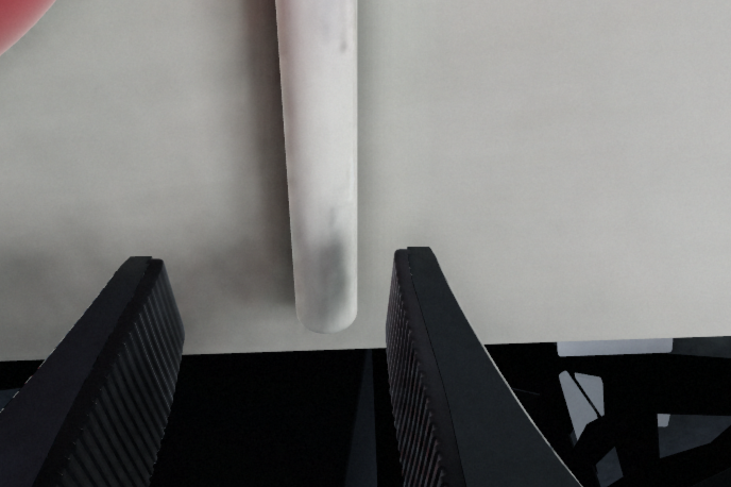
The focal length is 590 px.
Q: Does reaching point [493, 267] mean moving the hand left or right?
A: right
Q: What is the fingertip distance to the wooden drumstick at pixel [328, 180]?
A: about 1 inch
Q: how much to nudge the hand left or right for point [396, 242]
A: right: 1 inch
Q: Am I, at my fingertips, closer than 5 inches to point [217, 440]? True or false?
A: false
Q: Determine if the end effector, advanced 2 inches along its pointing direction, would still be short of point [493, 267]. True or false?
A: false
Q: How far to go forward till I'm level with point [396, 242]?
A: about 1 inch
